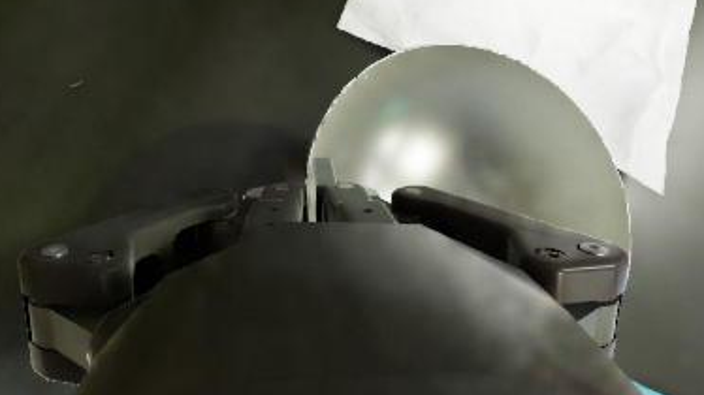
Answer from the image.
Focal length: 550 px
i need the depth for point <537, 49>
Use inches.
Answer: Point <537, 49> is at a depth of 12.6in.
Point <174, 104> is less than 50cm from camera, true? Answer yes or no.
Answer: yes
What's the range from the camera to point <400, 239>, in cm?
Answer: The depth of point <400, 239> is 6.6cm.
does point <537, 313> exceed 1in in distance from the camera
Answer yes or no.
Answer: yes
